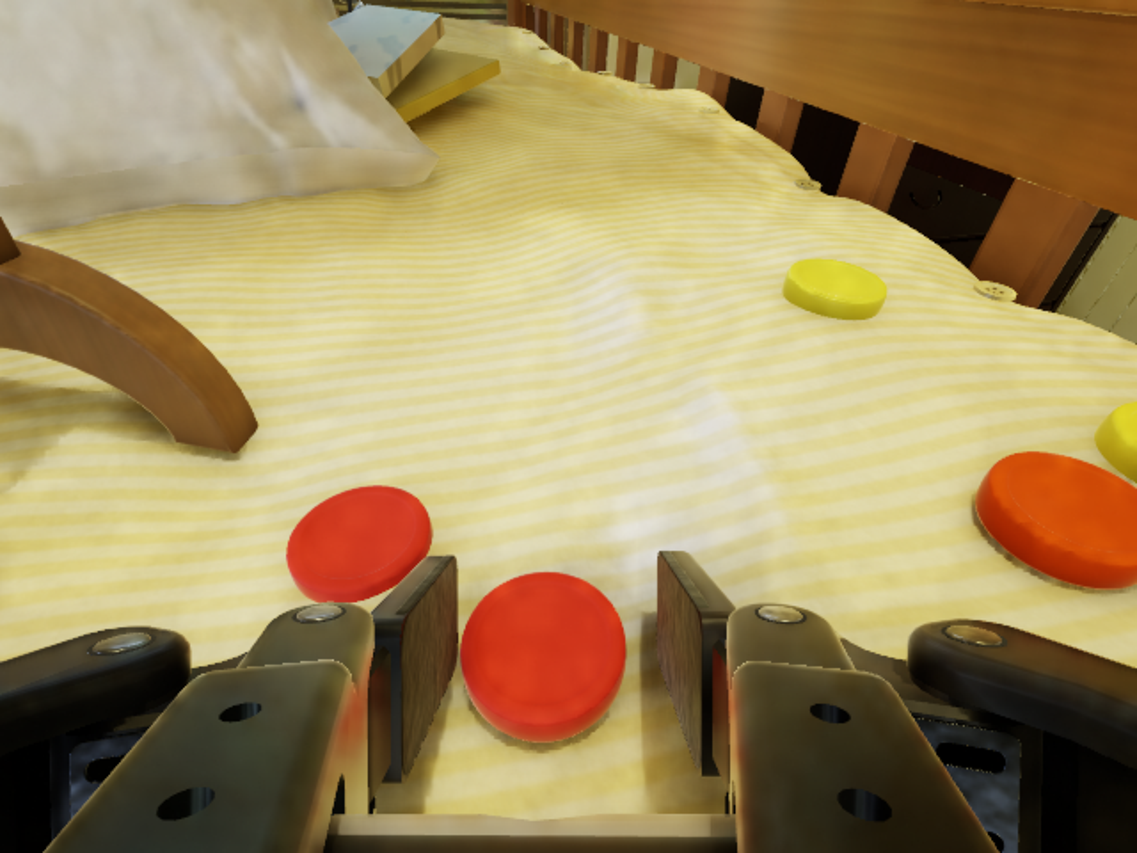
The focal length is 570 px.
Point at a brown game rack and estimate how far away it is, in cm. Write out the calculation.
Position in the image: (192, 381)
Edge pixels: (99, 378), (143, 295)
Span in pixels = sqrt((143 - 99)**2 + (378 - 295)**2) = 94 px
Actual span ~ 2.5 cm
Depth = focal length * actual span / span in pixels = 570 * 2.5 / 94 = 15.2 cm
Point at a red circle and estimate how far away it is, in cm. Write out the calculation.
Position in the image: (572, 631)
Edge pixels: (543, 572), (543, 742)
Span in pixels = 742 - 572 = 170 px
Actual span ~ 3.2 cm
Depth = focal length * actual span / span in pixels = 570 * 3.2 / 170 = 10.7 cm
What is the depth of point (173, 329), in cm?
14.9
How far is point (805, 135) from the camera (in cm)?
109.6
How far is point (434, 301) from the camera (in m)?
0.214
